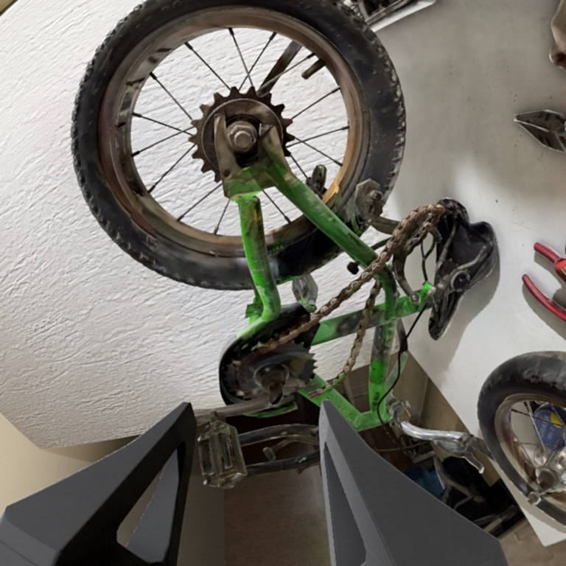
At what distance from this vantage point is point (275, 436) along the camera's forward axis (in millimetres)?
508

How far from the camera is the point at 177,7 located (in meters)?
0.14

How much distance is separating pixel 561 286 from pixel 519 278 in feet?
0.22

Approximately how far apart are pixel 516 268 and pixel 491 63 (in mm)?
232

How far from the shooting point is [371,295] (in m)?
0.32

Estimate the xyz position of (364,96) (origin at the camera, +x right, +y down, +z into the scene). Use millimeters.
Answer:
(70, -161, 204)

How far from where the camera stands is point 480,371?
0.40m

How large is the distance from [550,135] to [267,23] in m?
0.25

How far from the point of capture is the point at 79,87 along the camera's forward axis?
153 millimetres

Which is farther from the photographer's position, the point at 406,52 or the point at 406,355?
the point at 406,355

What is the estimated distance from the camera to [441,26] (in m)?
0.19

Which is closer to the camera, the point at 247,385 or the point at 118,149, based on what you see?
the point at 118,149

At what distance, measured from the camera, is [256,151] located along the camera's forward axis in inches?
7.61

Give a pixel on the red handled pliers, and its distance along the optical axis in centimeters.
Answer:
[556, 308], 19.9 centimeters

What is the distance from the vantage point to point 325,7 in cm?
15.1

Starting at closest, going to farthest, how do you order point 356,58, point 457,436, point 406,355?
point 356,58
point 457,436
point 406,355

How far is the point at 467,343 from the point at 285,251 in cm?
38.4

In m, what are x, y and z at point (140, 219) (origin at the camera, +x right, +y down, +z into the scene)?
(-0.128, -0.057, 0.231)
